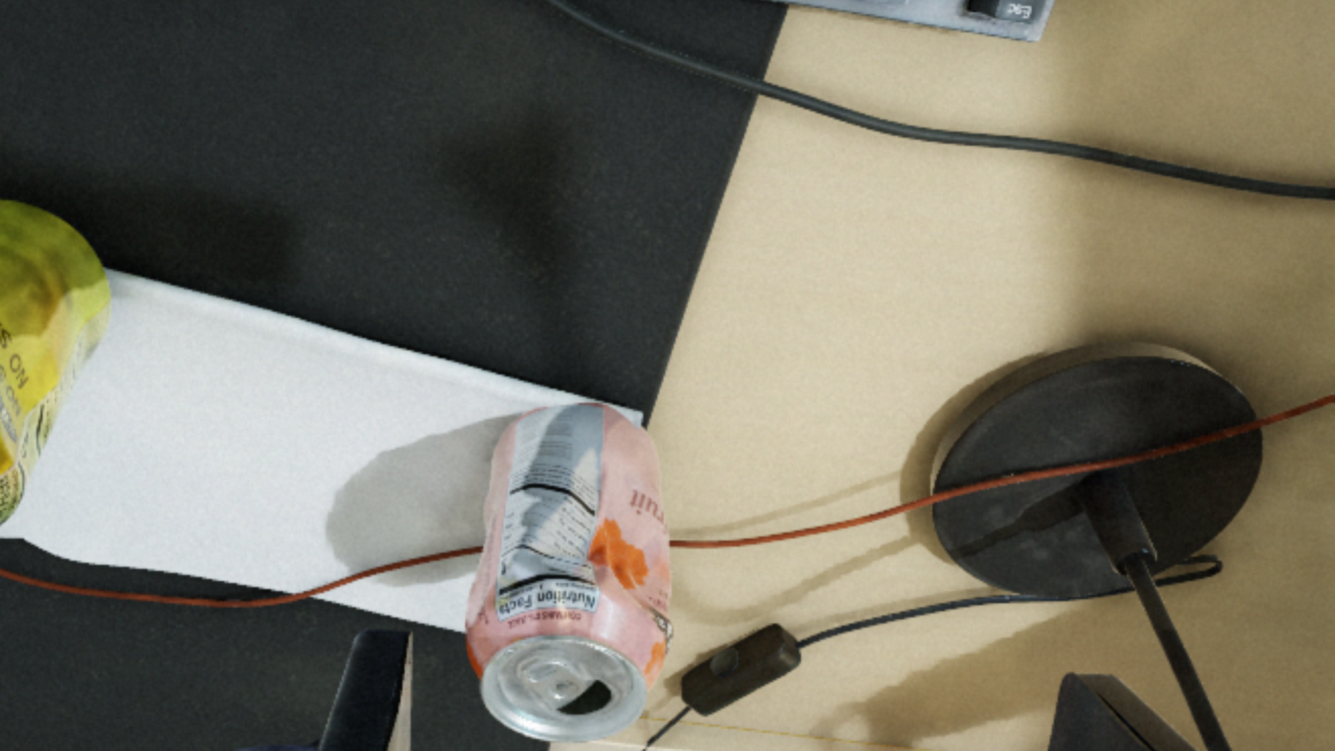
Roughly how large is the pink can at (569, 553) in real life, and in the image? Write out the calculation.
True size ≈ 12.1 cm
Edges: (569, 404), (569, 742)
Size in pixels = 742 − 404 = 338 px
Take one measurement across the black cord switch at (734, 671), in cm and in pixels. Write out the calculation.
True size ≈ 6.0 cm
Edges: (684, 700), (796, 638)
Size in pixels = √((796 − 684)² + (700 − 638)²) = 128 px
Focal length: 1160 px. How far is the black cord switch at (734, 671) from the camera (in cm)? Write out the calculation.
Distance = focal length × true size / size in pixels = 1160 × 6.0 / 128 = 54.4 cm
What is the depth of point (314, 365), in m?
0.43
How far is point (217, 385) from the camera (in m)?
0.45
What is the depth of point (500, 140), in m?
0.39
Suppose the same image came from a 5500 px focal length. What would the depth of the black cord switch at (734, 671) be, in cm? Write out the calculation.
Distance = focal length × true size / size in pixels = 5500 × 6.0 / 128 = 257.8 cm
